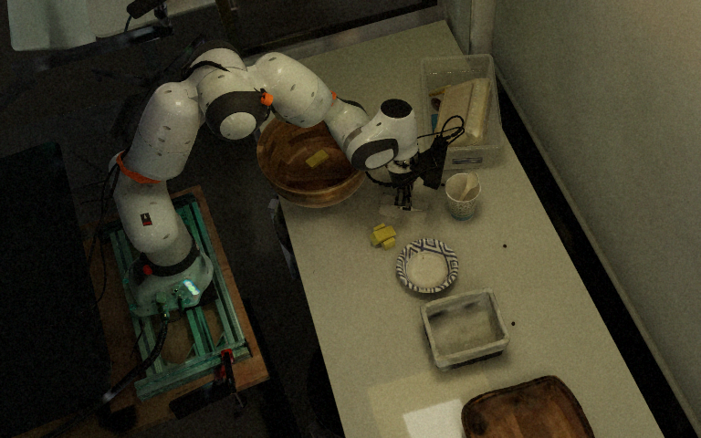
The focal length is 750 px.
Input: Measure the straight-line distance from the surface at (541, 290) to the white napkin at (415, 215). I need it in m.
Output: 0.38 m.
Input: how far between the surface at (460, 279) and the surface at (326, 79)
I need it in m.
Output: 0.78 m.
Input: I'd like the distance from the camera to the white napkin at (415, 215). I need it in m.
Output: 1.97 m.
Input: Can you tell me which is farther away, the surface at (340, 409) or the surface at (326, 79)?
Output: The surface at (326, 79).
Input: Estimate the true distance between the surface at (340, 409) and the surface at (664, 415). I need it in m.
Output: 0.79 m.
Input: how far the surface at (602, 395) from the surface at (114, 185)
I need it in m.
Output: 1.15 m.
